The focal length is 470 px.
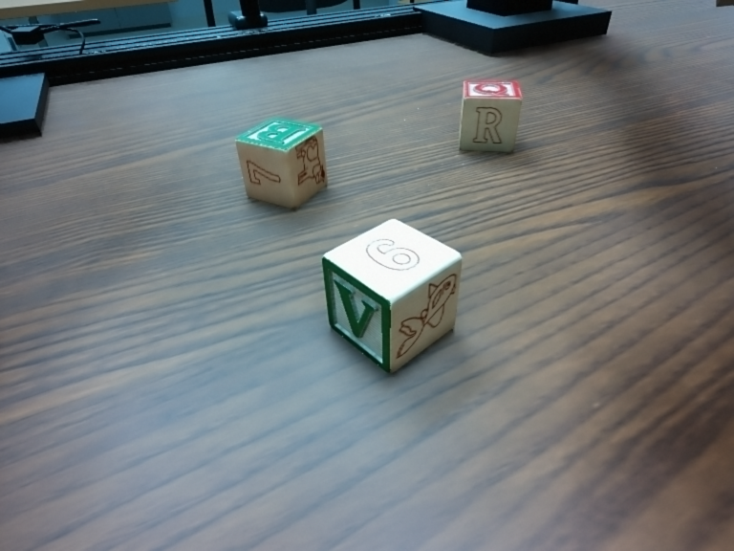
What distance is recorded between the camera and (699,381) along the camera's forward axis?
137mm

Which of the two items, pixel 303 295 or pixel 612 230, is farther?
pixel 612 230

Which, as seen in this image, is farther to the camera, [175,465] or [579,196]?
[579,196]

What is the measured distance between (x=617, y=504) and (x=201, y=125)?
30.4cm

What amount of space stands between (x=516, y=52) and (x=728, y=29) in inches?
9.31

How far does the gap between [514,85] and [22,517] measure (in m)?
0.273

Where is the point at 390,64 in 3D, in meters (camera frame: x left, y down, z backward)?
(-0.021, -0.185, -0.416)

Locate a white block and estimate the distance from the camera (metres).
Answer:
[370, 284], 0.128 metres

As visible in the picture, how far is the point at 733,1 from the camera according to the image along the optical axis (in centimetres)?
7.3

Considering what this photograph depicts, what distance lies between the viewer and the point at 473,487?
0.114 m

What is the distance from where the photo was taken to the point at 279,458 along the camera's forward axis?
0.400ft

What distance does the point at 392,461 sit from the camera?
12.0 centimetres

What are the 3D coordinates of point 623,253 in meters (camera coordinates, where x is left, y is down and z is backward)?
(-0.101, -0.008, -0.186)

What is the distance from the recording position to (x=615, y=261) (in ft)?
0.599

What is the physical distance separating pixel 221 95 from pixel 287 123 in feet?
0.550

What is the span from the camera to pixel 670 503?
0.110 metres

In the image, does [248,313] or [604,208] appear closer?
[248,313]

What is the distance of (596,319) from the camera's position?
0.158 metres
